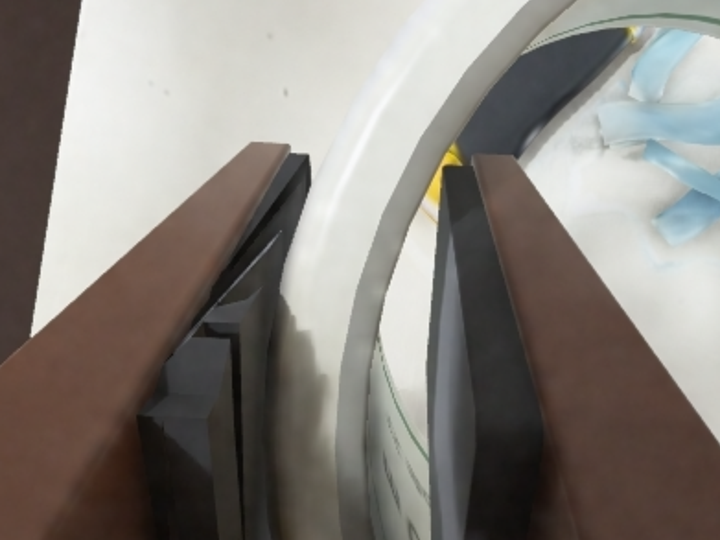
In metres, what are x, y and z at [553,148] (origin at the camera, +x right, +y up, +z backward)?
(0.089, 0.056, -0.261)

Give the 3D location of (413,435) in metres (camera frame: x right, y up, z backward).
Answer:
(0.008, -0.022, -0.086)

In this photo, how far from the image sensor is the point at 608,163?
26.2cm

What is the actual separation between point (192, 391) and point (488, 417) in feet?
0.046

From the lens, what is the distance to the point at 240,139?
10.26 inches

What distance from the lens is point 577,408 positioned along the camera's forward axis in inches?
1.07

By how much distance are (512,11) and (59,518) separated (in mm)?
34

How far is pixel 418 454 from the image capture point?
0.270ft

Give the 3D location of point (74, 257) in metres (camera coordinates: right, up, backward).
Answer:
(-0.125, 0.008, -0.269)

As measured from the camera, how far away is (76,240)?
0.268m

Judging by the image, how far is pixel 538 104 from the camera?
0.775 ft

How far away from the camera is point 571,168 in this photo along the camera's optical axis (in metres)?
0.263

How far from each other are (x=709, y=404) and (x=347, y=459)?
0.973ft

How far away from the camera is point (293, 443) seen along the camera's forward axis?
0.041m

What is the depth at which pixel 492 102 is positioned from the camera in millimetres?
236

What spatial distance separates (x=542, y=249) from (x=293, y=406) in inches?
0.77

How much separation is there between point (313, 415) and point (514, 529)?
15mm

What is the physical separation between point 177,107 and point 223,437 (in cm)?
25.1
